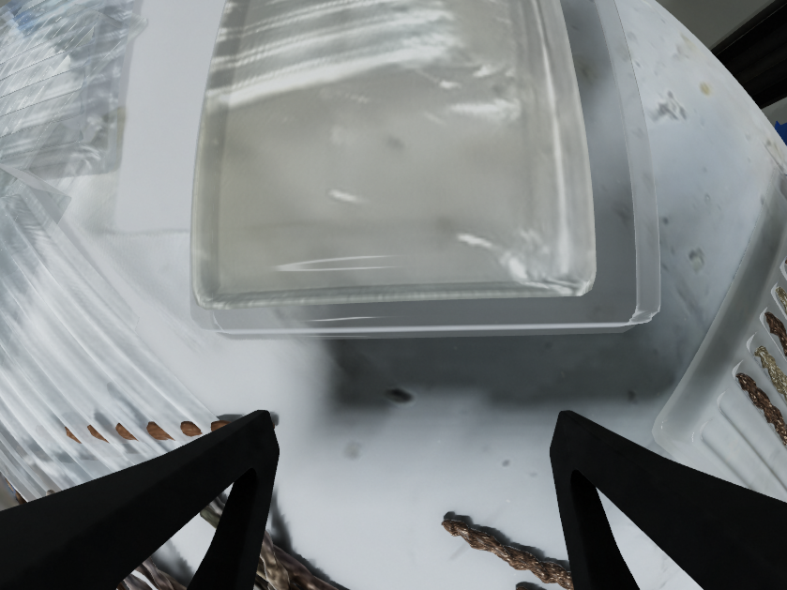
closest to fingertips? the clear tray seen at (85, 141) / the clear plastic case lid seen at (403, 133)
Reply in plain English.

The clear plastic case lid is the closer one.

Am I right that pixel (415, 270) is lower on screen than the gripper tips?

No.

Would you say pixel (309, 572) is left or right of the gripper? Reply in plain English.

Left, I think.

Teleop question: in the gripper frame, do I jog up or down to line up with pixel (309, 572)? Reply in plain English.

In the gripper's frame, pointing straight at pixel (309, 572) requires the gripper to move down.

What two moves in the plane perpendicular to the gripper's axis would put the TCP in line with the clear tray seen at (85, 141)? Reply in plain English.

The gripper should go 0.139 m left and 0.088 m up.

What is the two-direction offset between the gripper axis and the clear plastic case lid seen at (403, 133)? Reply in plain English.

You'd move 0.003 m left and 0.069 m up.

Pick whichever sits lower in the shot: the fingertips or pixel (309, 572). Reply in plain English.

Pixel (309, 572) is lower in the shot.

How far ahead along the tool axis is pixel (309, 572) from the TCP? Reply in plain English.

Approximately 0.006 m.

